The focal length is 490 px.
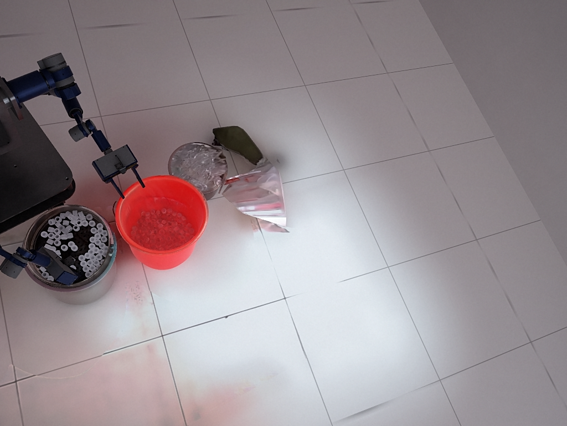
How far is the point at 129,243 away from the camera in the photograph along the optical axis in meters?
2.016

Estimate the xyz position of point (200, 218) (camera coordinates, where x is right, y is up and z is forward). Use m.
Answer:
(-0.375, -0.026, 2.237)

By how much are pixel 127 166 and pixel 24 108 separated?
565mm

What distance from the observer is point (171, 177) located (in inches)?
86.49

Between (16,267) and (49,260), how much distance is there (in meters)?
0.136

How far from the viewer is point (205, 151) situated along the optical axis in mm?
2443

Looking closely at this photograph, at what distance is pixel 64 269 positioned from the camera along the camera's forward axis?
176.4 centimetres

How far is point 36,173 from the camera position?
2020 millimetres

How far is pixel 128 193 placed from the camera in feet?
6.957

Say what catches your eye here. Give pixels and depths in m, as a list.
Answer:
- round perforated steamer tray (31, 242): 1.964 m
- large round container (88, 298): 2.089 m
- shiny angular package (267, 197): 2.479 m
- red plastic bucket (154, 226): 2.264 m
- dark green sack (238, 142): 2.586 m

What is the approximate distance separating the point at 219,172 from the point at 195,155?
0.476ft

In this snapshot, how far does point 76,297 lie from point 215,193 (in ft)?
2.748

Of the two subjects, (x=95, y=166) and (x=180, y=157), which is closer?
(x=95, y=166)

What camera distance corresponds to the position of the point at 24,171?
2.013 meters

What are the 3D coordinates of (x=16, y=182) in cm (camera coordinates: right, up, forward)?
(-107.5, 12.1, 198.6)

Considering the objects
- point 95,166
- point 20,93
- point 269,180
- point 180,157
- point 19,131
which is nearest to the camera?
point 20,93

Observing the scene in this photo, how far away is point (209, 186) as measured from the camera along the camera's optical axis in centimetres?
238.9

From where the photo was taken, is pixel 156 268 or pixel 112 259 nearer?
pixel 112 259
